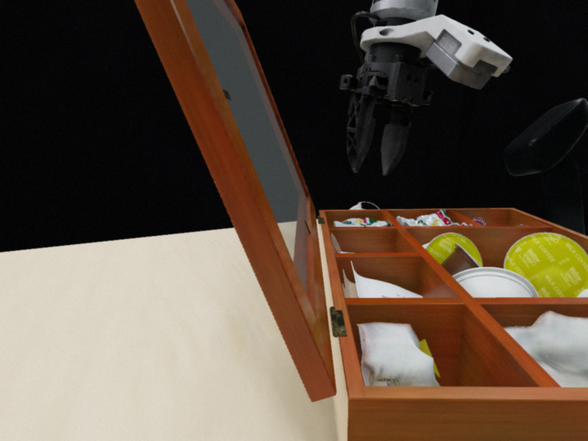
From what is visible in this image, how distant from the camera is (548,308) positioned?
0.545ft

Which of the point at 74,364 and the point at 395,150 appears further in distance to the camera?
the point at 395,150

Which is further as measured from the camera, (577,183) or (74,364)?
(577,183)

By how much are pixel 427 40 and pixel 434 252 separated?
18.3 cm

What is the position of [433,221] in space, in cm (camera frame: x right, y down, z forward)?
(13.1, 0.1, 33.5)

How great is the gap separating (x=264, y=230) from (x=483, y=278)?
0.154 m

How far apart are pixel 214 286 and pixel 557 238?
266 millimetres

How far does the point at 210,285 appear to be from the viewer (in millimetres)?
308

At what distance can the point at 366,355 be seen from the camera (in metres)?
0.141

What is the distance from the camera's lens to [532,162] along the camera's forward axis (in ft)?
1.691

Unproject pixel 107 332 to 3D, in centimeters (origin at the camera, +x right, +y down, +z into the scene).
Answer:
(-12.5, 7.5, 23.9)

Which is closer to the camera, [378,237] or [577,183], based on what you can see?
[378,237]

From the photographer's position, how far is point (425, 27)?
28.5 cm

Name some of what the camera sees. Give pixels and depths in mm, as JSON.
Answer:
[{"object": "office chair", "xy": [545, 159], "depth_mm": 515}]

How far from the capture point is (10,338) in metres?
0.234

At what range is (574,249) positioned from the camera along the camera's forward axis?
0.830 feet

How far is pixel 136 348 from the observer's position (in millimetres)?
221

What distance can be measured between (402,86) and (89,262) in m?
0.354
